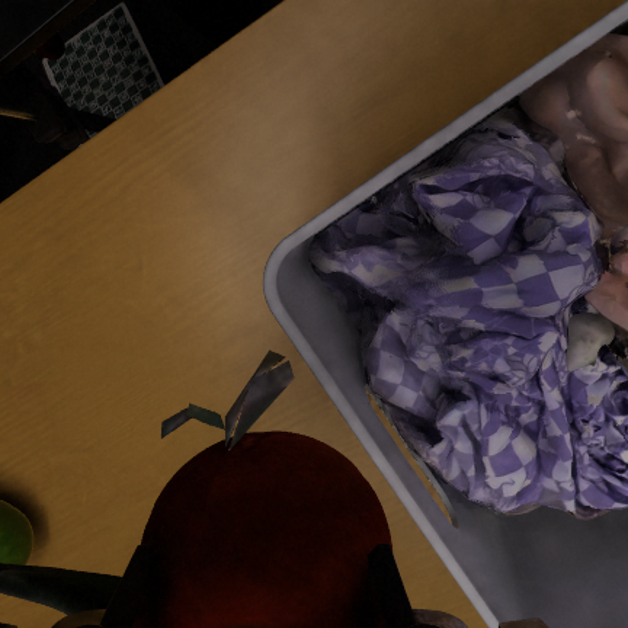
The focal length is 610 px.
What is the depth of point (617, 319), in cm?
31.3
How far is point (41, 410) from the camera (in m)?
0.502
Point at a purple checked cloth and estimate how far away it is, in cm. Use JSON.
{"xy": [470, 358], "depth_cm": 31.1}
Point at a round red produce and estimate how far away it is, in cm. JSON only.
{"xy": [275, 550], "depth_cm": 15.0}
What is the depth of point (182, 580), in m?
0.153
